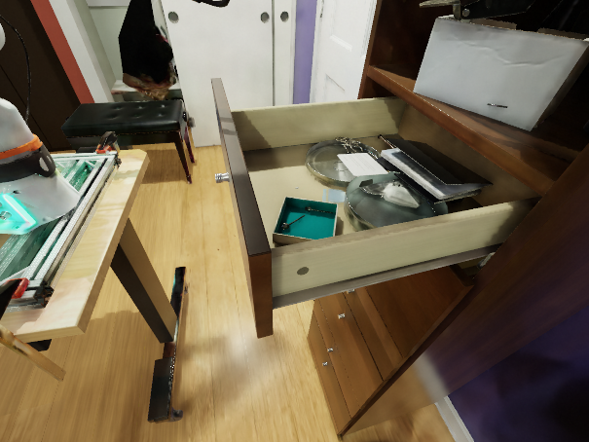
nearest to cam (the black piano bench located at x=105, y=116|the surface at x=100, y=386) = The surface at x=100, y=386.
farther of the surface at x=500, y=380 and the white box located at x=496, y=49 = The surface at x=500, y=380.
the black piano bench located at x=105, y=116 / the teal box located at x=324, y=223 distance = 186.8 cm.
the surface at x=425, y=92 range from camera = 35.8 cm.
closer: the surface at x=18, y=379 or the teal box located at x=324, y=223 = The teal box located at x=324, y=223.
